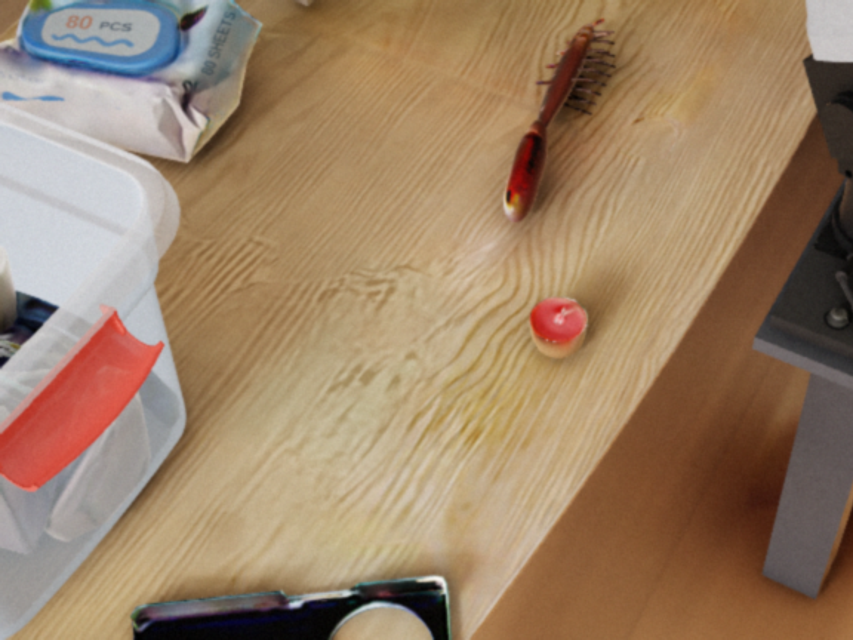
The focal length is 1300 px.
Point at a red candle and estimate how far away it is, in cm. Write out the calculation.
Position in the image: (551, 335)
Endpoints: (558, 296), (558, 358)
Size in pixels = 358 - 296 = 62 px
Real size ≈ 3.9 cm
Depth = focal length · real size / size in pixels = 1300 · 3.9 / 62 = 81.8 cm
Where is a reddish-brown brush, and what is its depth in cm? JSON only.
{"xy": [529, 178], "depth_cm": 85.7}
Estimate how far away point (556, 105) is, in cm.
90.3
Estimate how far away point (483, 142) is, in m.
0.916
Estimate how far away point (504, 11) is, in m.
1.010
